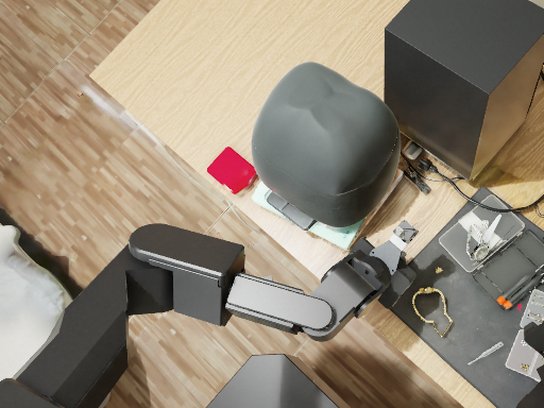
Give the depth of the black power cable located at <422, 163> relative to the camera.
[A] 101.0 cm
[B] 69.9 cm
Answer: A
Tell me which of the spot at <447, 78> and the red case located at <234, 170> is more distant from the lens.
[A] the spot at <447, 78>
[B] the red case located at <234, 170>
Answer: B
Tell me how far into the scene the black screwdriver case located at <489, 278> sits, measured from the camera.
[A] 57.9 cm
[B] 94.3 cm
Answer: B
